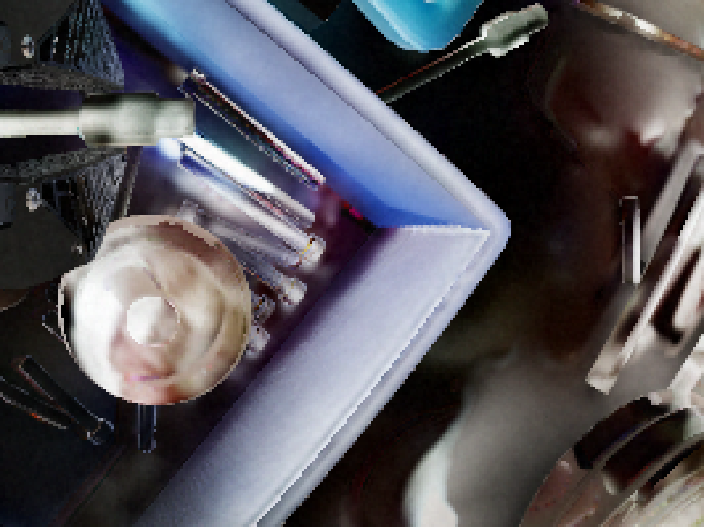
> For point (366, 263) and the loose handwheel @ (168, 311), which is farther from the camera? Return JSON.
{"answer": "point (366, 263)"}
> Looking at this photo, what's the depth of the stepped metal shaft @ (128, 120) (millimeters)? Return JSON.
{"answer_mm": 178}
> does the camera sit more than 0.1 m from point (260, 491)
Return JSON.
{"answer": true}
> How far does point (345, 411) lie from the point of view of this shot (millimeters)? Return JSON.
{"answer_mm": 208}
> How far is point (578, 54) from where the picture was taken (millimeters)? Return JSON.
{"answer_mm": 280}
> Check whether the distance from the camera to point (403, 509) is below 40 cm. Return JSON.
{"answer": true}
